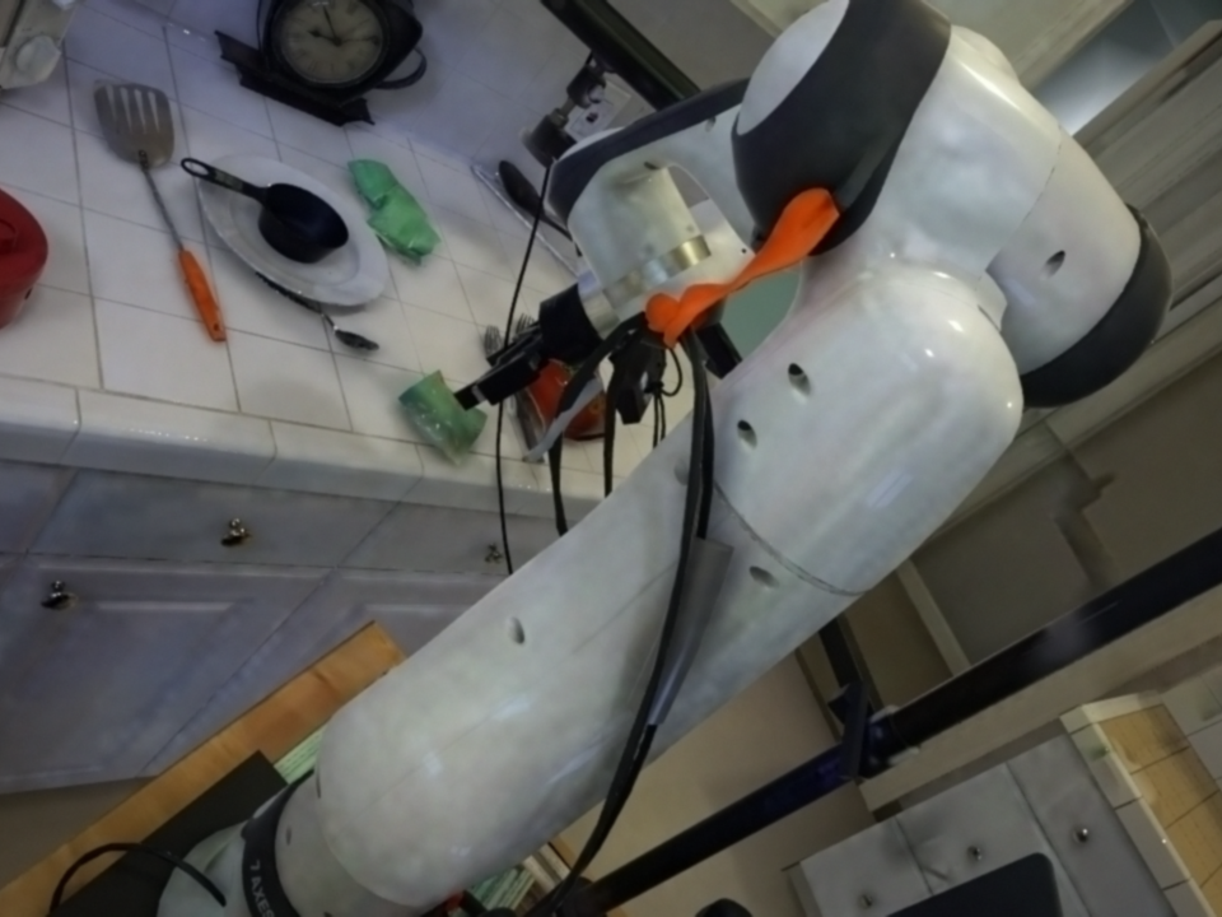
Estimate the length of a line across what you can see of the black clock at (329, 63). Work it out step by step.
Real size ≈ 23.9 cm
Opposite edges: (234, 63), (426, 63)
Apparent size = 426 − 234 = 192 px
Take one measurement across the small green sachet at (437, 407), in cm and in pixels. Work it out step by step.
Real size ≈ 8.8 cm
Opposite edges: (413, 384), (473, 442)
Apparent size = √((473 − 413)² + (442 − 384)²) = 83 px
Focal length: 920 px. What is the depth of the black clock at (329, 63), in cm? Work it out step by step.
Distance from the camera = focal length × real size / apparent size = 920 × 23.9 / 192 = 114.5 cm
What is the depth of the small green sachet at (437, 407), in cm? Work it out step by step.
Distance from the camera = focal length × real size / apparent size = 920 × 8.8 / 83 = 97.5 cm
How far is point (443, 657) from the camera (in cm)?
40.8
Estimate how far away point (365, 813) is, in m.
0.376
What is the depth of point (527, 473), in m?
1.058
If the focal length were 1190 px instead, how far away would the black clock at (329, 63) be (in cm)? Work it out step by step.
Distance from the camera = focal length × real size / apparent size = 1190 × 23.9 / 192 = 148.1 cm
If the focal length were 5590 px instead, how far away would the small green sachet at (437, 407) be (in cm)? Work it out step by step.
Distance from the camera = focal length × real size / apparent size = 5590 × 8.8 / 83 = 592.7 cm
